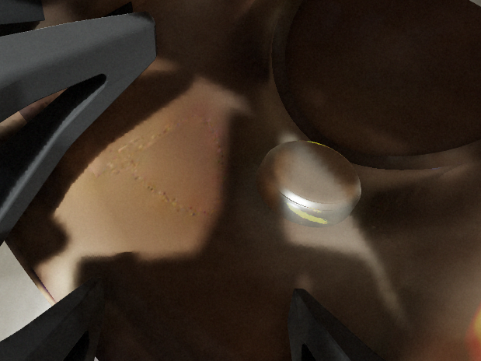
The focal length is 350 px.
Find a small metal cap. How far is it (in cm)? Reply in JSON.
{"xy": [294, 169], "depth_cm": 15.6}
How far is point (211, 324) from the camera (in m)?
0.13
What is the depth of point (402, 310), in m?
0.12
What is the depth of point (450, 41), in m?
0.14
